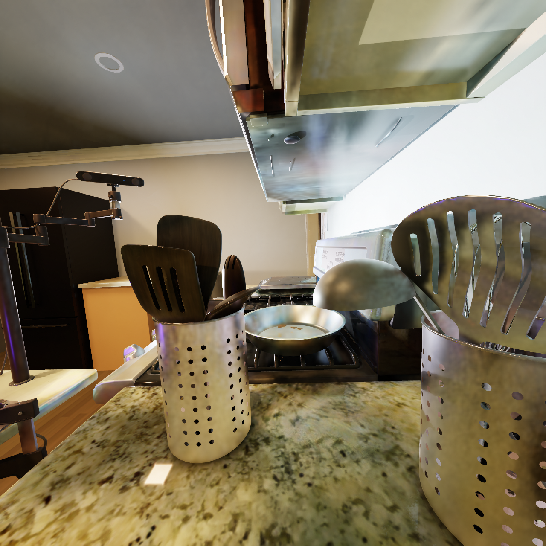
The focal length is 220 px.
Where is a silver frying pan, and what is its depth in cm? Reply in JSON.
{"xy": [306, 330], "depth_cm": 61.6}
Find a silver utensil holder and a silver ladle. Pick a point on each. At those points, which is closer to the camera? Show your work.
Silver utensil holder: at (186, 426), depth ≈ 26.8 cm
Silver ladle: at (386, 282), depth ≈ 17.6 cm
Comparison: 17.6 < 26.8
Closer to the camera: silver ladle
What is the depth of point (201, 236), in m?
0.237
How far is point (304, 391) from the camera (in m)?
0.400
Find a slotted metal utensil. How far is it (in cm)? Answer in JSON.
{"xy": [479, 332], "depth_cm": 16.2}
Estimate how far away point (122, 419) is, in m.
0.354
